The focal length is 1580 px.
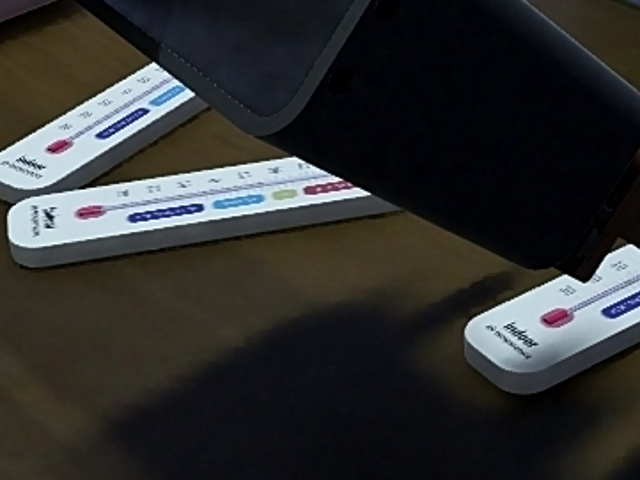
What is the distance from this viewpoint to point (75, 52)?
24.54 inches

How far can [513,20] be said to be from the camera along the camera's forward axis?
0.949ft

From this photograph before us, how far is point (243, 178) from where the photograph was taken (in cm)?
52.0

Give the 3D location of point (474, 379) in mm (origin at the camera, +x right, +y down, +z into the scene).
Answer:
(43, 39, 439)

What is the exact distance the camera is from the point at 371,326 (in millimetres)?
462

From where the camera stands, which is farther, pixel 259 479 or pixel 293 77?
pixel 259 479

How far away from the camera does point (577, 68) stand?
30.5 centimetres

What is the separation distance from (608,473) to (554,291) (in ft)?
0.228

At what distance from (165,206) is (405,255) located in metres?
0.080

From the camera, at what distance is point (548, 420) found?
1.386 feet

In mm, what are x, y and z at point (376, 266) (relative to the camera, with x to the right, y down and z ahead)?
(18, 8, 488)

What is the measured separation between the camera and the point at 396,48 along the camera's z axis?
0.274 meters

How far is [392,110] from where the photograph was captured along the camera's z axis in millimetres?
280

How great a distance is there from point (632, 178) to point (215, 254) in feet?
0.631

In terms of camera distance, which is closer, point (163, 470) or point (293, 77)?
point (293, 77)

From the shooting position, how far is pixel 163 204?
0.510 metres

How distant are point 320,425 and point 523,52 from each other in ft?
0.538

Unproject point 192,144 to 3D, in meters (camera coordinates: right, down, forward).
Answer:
(-0.045, -0.034, 0.558)

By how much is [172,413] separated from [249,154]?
13.8 cm

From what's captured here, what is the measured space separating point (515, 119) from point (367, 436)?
146 mm
